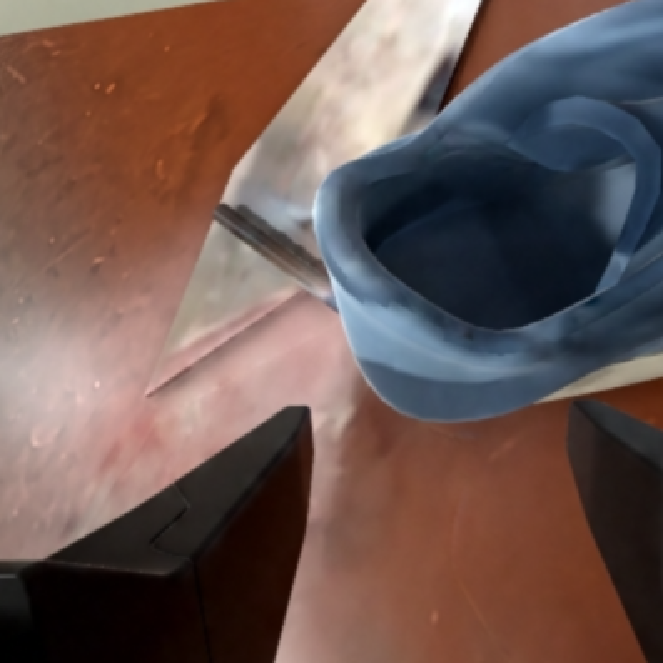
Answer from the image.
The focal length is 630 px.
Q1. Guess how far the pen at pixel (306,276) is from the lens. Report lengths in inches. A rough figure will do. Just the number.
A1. 10

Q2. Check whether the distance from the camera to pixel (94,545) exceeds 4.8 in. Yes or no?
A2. no

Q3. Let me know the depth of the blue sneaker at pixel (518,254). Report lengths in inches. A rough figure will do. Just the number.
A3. 8

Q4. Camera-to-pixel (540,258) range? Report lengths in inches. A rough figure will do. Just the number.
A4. 8

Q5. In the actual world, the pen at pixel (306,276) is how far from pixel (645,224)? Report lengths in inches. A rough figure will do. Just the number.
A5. 6

